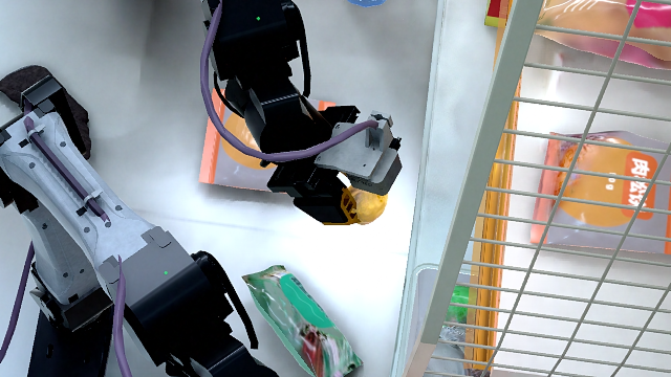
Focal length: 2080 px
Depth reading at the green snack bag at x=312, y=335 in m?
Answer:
approximately 2.3m
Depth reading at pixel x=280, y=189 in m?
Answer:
approximately 2.0m
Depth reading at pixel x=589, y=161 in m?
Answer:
approximately 1.9m
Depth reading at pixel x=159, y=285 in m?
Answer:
approximately 1.7m
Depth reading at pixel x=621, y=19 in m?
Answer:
approximately 2.0m
